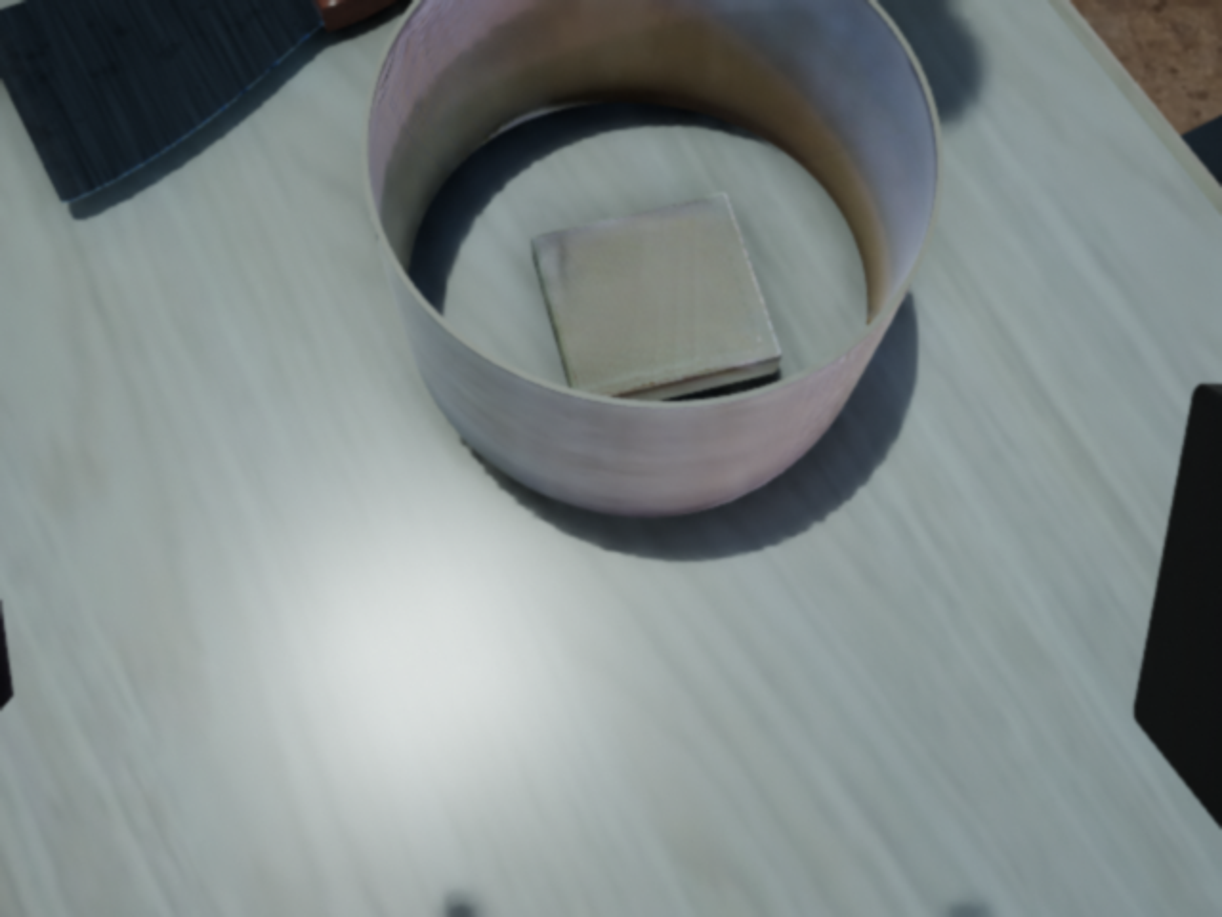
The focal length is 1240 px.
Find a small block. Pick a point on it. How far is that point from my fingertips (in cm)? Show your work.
Where the fingertips would meet: pixel (587, 541), depth ≈ 9.5 cm
Small block: pixel (701, 312), depth ≈ 28.6 cm
Ahead = object depth − fingertip depth = 28.6 − 9.5 = 19.1 cm
Right of the fingertips ≈ 2.3 cm
Down from the fingertips ≈ -4.0 cm
Straight-line distance = √(ahead² + right² + down²) = √(19.1² + 2.3² + (-4.0)²) = 19.6 cm
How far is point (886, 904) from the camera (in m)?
0.25
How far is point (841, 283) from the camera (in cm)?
30.2
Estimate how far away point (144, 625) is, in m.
0.27
